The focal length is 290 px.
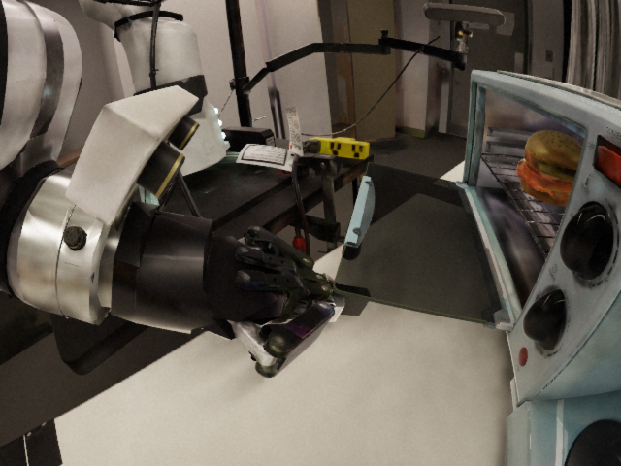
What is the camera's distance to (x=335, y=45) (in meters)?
0.58

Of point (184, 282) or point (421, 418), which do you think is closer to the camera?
point (184, 282)

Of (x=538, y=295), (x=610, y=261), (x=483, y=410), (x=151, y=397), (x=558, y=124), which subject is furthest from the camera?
(x=558, y=124)

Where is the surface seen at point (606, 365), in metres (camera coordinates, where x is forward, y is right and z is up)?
(0.089, 0.170, -0.076)

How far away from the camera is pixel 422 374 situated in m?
0.20

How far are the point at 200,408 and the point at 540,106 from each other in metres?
0.33

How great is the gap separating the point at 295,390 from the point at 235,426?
0.178ft

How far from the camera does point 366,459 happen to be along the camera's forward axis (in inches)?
5.76

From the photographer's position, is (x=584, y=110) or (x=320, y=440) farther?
(x=320, y=440)

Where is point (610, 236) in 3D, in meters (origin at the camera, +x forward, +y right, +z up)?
(0.073, 0.125, -0.001)

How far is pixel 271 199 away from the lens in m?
0.42

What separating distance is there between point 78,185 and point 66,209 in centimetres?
5.5

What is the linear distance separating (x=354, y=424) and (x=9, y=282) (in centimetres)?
23.3

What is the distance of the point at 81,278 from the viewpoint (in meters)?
0.11

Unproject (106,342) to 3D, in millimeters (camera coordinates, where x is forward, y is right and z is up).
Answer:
(221, -202, -108)

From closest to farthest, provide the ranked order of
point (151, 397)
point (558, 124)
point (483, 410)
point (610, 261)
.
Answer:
point (610, 261) < point (483, 410) < point (151, 397) < point (558, 124)

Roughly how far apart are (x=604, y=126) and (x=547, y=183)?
0.15 metres

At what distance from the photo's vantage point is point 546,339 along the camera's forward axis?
11.6 centimetres

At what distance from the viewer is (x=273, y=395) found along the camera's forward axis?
0.20 m

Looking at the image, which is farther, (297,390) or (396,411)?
(297,390)

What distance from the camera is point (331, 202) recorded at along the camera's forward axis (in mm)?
446

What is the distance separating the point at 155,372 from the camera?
0.21m

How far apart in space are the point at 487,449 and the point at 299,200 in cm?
35.4
